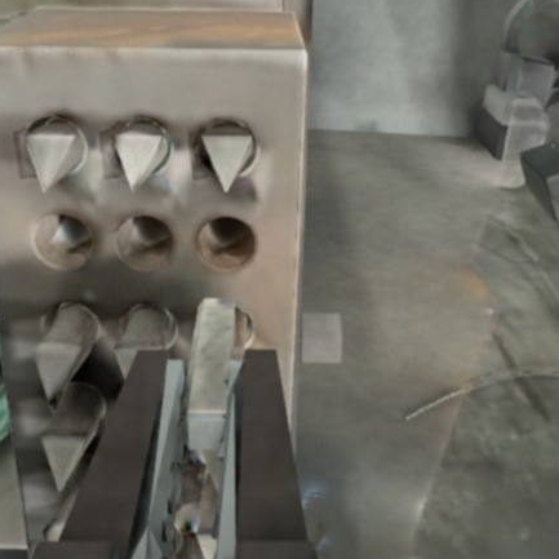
How far away from the viewer does the surface at <85, 71> sit?
Options: 14 cm | 21 cm
14 cm
From where this photo was taken, how far away is the surface at <324, 319>?
Options: 58 cm | 38 cm | 26 cm
26 cm
Say the depth of the surface at <247, 398>.
Options: 10 cm | 5 cm
10 cm
From the camera's point of view, is the surface at <315, 240> or the surface at <165, 553> farther away?
Options: the surface at <165, 553> | the surface at <315, 240>
the surface at <315, 240>
Order the surface at <546, 407> and the surface at <368, 156> by distance to the camera: which is closest?
Options: the surface at <546, 407> | the surface at <368, 156>
the surface at <546, 407>
How far apart, point to point, are the surface at <247, 398> and the surface at <165, 553>? No need to be exact.
2 cm
Report the point-to-point distance between the surface at <324, 319> and the surface at <315, 240>.
Options: 115 cm | 30 cm | 15 cm | 58 cm
58 cm
